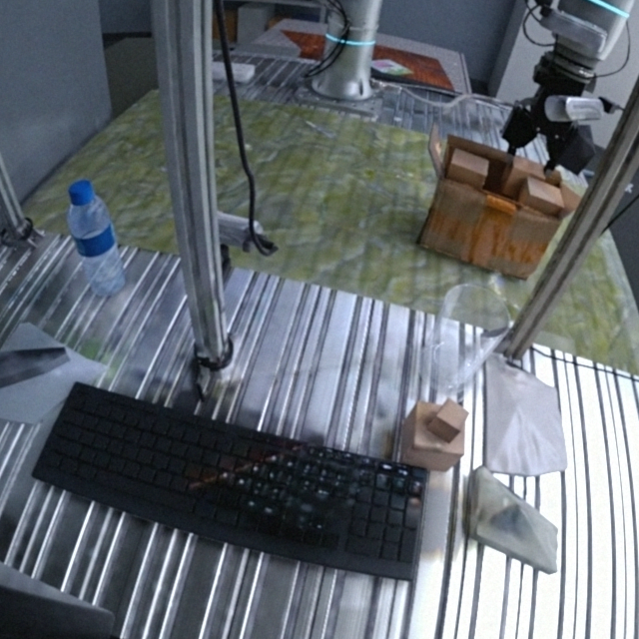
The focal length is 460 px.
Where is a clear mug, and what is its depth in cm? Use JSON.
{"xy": [479, 314], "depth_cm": 56.1}
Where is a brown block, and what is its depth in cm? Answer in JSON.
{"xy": [439, 442], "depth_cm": 48.7}
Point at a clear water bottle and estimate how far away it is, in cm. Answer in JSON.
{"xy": [96, 236], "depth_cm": 52.1}
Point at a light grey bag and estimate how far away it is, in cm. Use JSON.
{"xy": [516, 400], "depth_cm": 57.8}
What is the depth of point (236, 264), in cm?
67.8
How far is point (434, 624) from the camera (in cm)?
42.9
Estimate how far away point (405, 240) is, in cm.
75.7
